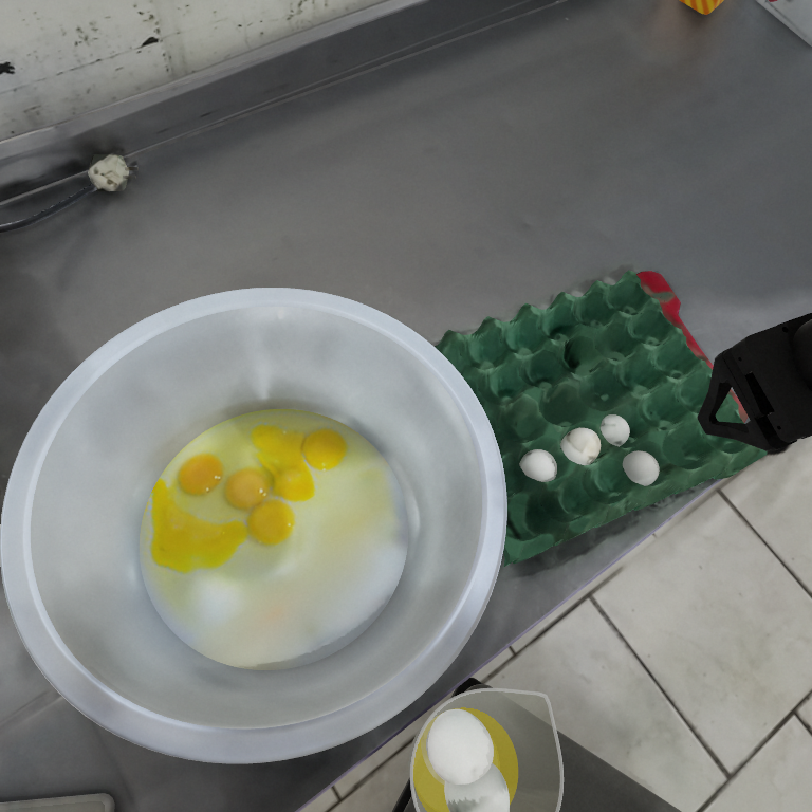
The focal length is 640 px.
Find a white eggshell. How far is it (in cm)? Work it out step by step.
Location: (466, 758)
Edge pixels: (428, 746), (493, 746)
Size in the image = 493 − 428 = 65 px
Real size ≈ 4.3 cm
Distance from the camera = focal length × real size / size in the image = 640 × 4.3 / 65 = 42.3 cm
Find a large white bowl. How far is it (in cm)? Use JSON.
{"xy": [247, 535], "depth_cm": 64.9}
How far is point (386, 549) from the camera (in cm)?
65.8
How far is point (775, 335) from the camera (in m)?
0.377
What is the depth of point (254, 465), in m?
0.682
